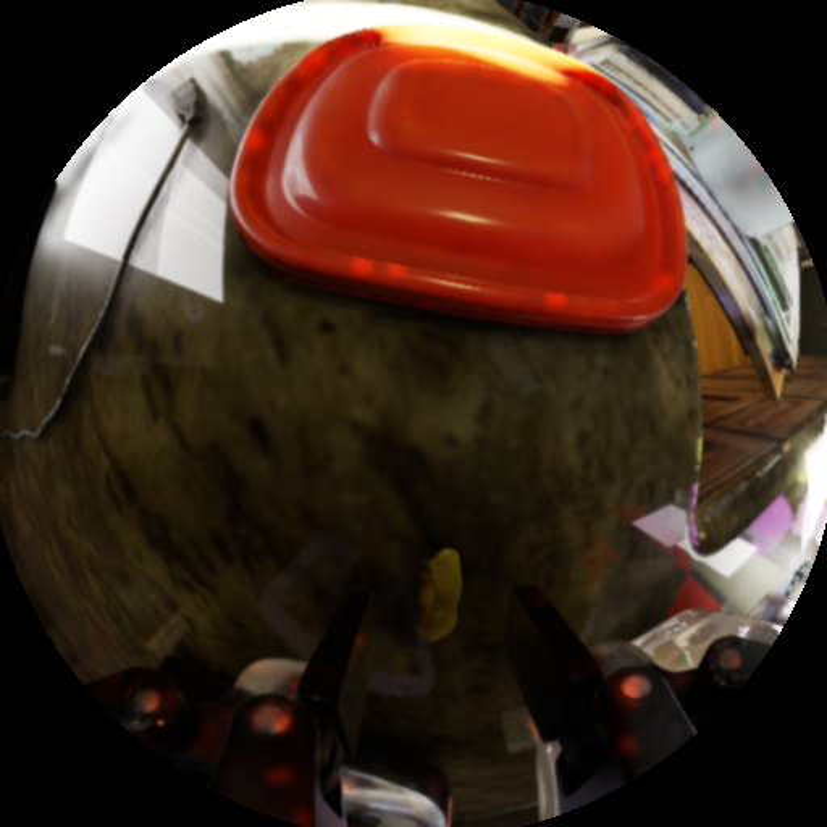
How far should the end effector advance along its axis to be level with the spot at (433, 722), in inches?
1.0 in
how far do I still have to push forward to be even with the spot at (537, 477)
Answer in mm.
9 mm
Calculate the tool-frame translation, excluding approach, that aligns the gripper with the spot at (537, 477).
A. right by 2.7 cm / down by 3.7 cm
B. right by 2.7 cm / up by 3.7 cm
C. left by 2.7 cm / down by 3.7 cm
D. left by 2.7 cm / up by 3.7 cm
B
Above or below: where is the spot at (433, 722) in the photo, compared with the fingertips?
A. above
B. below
B
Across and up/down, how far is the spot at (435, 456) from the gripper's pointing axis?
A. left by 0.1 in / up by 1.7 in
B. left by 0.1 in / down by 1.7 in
A
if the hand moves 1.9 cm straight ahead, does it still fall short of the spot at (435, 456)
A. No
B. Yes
A
